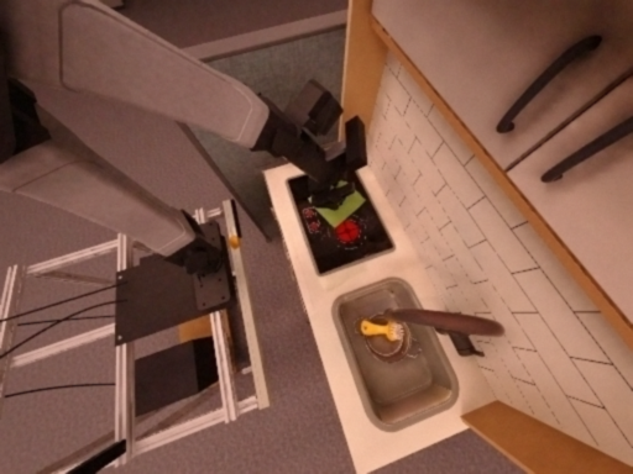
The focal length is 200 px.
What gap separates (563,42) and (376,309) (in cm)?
46.1

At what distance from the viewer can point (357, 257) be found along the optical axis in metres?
0.463

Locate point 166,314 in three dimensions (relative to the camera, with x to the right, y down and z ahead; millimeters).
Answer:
(-319, 164, 433)

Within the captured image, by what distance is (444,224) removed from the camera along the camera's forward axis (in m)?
0.351

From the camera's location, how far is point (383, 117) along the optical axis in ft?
1.381

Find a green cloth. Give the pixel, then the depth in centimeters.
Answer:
[345,207], 50.5 centimeters

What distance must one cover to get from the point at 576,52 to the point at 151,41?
28.3cm

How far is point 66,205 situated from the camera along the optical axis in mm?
192

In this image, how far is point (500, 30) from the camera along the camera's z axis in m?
0.157

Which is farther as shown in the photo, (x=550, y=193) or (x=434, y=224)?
(x=434, y=224)

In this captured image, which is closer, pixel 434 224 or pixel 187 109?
pixel 187 109

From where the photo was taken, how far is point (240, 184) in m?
0.698

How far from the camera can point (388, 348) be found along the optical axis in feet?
1.484

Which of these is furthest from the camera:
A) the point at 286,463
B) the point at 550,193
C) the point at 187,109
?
the point at 286,463

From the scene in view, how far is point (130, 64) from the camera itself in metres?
0.151

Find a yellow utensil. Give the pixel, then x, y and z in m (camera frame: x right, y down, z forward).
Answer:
[392, 330], at (0.167, 0.205, 0.449)

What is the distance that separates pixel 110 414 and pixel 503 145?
1.574m

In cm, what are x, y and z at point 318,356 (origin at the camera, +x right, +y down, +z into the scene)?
(0.9, 56.2, 96.1)

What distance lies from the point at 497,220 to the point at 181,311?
0.575 meters
